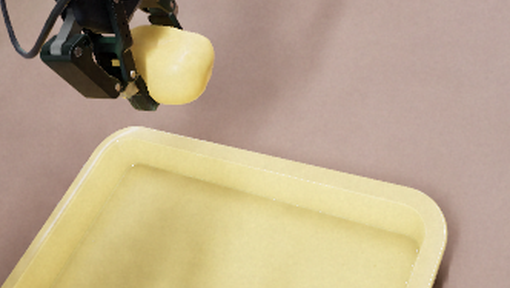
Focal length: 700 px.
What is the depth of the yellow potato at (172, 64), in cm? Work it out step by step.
Physical size ≈ 5.8 cm
Endpoints: (172, 27), (172, 104)
Size in the image = 104 − 27 = 77 px
Depth = focal length × physical size / size in the image = 700 × 5.8 / 77 = 52.7 cm
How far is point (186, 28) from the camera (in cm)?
77.8
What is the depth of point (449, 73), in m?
0.591
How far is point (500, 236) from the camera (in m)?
0.479
